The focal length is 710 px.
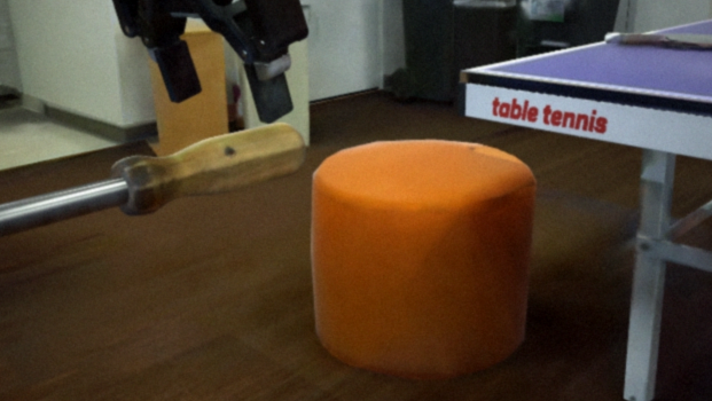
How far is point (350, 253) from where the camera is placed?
1589 mm

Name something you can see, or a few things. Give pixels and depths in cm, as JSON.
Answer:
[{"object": "foosball rod", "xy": [255, 149], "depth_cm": 43.5}]

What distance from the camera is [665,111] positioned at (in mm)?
980

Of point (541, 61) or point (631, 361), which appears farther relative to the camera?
point (631, 361)

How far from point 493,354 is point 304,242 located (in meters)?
0.925

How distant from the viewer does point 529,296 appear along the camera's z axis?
2011 mm

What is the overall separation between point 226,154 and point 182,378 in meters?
1.346

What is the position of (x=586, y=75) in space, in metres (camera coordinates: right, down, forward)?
(0.374, -0.204, 1.154)

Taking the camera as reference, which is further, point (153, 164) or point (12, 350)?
point (12, 350)

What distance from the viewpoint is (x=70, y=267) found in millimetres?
2244

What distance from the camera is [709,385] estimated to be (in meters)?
1.592

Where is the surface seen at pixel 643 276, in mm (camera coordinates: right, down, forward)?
(571, 151, 1411)

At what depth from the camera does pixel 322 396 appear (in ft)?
5.166

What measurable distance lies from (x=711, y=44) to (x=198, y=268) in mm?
1537

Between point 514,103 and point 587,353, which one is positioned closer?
point 514,103

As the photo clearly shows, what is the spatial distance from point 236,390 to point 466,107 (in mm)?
836

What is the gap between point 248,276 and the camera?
2160mm

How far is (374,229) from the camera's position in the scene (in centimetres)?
153.2
